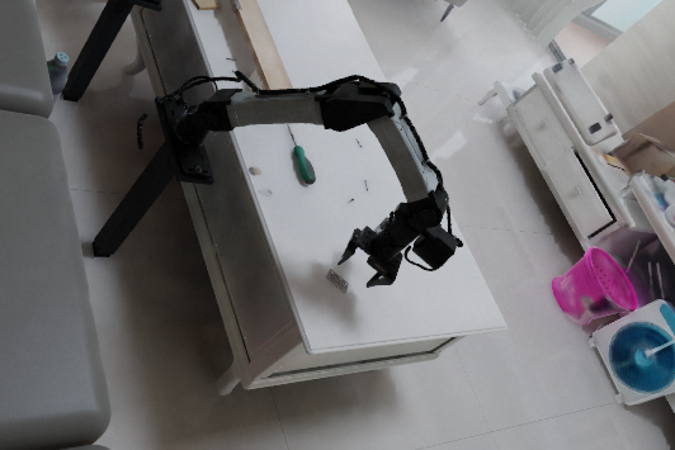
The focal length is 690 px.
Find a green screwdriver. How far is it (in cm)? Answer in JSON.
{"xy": [306, 169], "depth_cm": 159.6}
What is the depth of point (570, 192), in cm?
311.2
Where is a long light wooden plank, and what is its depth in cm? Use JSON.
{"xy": [250, 17], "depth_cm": 175.0}
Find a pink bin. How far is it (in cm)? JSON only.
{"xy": [612, 289], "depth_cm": 299.0}
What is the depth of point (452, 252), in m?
1.335
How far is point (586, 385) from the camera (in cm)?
270.8
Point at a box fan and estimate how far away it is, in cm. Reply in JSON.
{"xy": [657, 368], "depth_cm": 271.2}
